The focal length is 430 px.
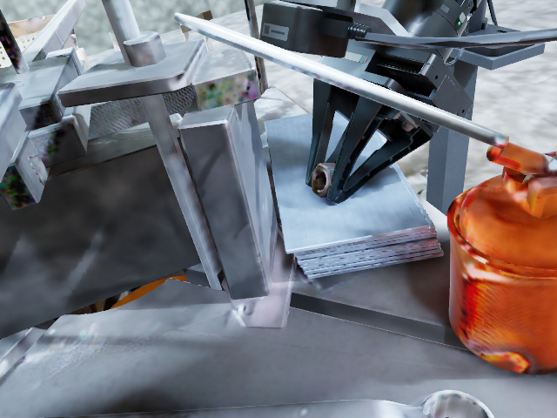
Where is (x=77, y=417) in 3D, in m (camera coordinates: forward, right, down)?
(0.225, -0.104, 0.108)

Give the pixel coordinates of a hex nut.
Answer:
(323,171)

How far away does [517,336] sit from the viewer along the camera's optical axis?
0.207m

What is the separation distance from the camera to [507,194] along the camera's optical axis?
0.194 metres

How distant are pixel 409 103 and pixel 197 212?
16.0 cm

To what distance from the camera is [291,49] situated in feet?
0.785

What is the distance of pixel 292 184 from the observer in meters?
0.338

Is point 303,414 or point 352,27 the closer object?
point 303,414

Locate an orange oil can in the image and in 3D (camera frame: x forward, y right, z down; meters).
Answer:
[491,255], at (0.196, 0.096, 0.021)

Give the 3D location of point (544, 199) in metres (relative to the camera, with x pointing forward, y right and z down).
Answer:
(0.179, 0.110, -0.004)

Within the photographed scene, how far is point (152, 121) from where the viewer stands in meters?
0.245

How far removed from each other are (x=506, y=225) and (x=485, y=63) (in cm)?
40.8

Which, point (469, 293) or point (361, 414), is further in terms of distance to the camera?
point (469, 293)

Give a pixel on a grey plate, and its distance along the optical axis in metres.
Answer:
[406,183], 0.322 metres

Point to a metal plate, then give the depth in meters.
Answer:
(417, 241), 0.285 meters

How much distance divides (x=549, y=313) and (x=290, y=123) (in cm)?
28.8

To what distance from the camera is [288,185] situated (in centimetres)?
33.8

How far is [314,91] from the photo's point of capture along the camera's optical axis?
30.7cm

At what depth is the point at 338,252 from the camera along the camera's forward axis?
0.940ft

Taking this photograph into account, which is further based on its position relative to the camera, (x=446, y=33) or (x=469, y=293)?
(x=446, y=33)
